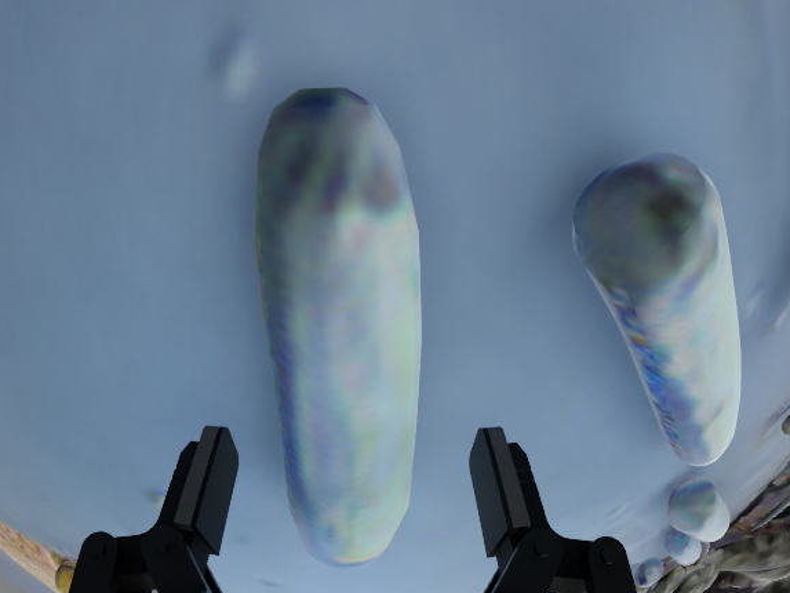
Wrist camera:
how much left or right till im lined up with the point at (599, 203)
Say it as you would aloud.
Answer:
Right: six centimetres.
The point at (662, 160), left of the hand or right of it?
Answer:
Right.
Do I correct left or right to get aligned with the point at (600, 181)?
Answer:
Right.
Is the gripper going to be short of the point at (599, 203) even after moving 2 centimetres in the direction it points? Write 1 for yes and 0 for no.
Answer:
0
